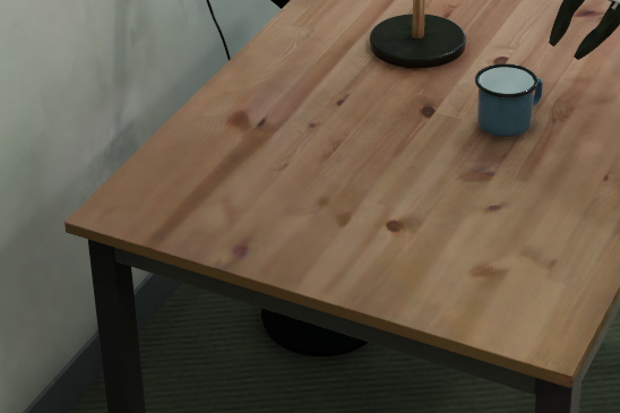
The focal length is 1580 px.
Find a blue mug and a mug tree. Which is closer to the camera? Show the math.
Blue mug: pixel (514, 105), depth ≈ 234.0 cm
Mug tree: pixel (424, 46), depth ≈ 258.9 cm
Compare the depths: 234.0 < 258.9
Answer: blue mug
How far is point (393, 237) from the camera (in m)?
2.188
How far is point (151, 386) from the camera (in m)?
3.055
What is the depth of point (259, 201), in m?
2.287
